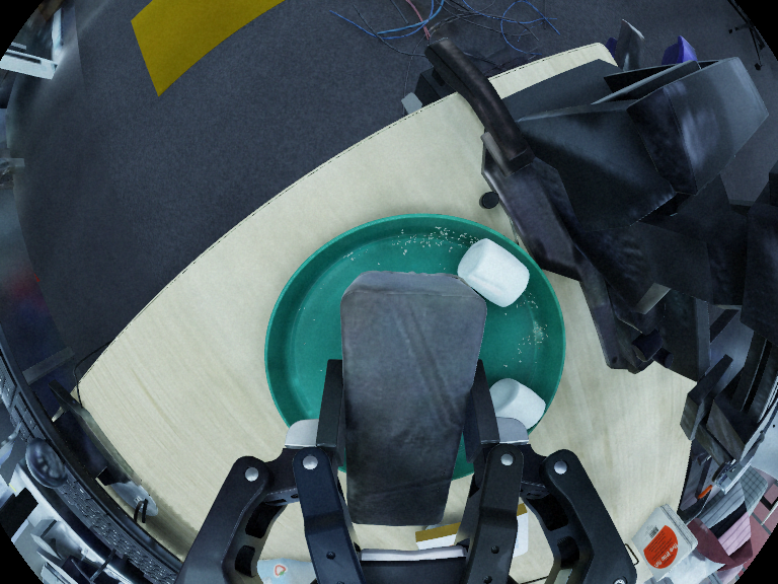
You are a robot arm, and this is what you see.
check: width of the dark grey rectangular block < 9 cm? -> yep
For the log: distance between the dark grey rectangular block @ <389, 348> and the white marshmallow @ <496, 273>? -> 8 cm
